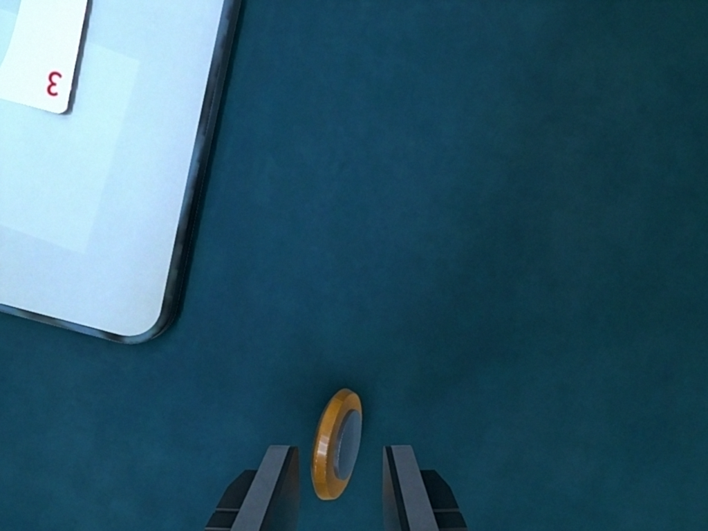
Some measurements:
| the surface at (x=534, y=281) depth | 10.7cm. |
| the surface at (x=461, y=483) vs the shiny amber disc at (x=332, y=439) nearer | The shiny amber disc at (x=332, y=439). |
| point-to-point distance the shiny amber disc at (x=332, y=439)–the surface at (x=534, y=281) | 8.7cm. |
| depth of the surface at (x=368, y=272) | 10.6cm. |
